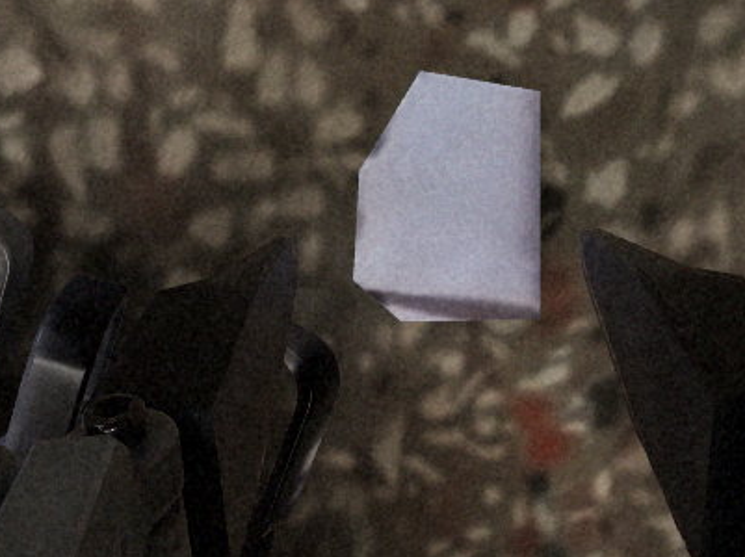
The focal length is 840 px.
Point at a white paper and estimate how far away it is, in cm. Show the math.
Position in the image: (483, 251)
Edge pixels: (446, 76), (446, 321)
Size in the image = 321 - 76 = 245 px
True size ≈ 4.6 cm
Distance from the camera = focal length * true size / size in the image = 840 * 4.6 / 245 = 15.8 cm
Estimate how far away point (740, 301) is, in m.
0.095
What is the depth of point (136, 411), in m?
0.071
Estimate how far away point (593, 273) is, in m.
0.128
